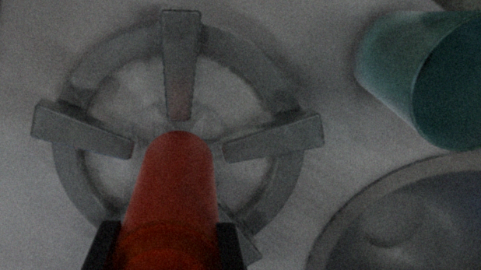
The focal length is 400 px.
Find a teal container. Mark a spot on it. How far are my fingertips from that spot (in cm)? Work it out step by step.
Where the fingertips would meet: at (169, 246), depth ≈ 13.5 cm
Teal container: at (476, 92), depth ≈ 16.2 cm
Ahead = object depth - fingertip depth = 16.2 - 13.5 = 2.7 cm
Right of the fingertips ≈ 12.3 cm
Down from the fingertips ≈ -5.9 cm
Total distance = √(ahead² + right² + down²) = √(2.7² + 12.3² + (-5.9)²) = 13.9 cm
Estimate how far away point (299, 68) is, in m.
0.20
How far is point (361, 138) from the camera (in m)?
0.21
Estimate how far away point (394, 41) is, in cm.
15.4
